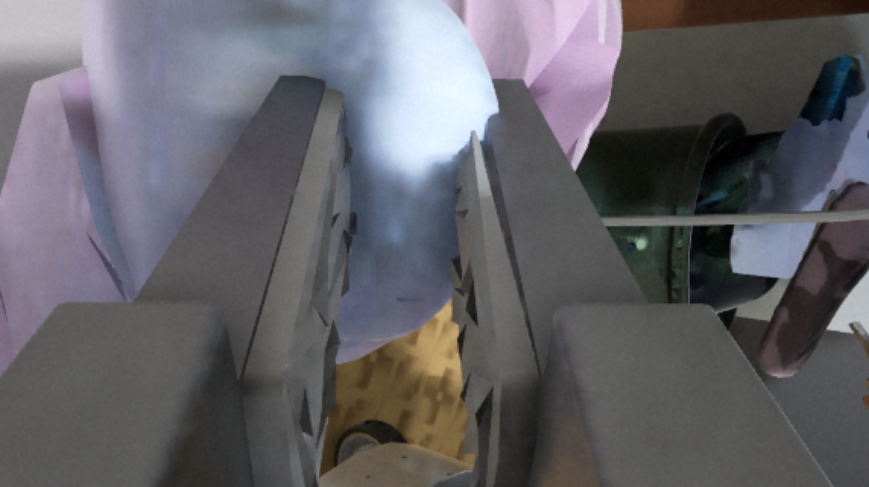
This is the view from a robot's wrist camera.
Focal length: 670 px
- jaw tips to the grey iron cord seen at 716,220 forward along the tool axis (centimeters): 24.1
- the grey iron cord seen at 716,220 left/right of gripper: right
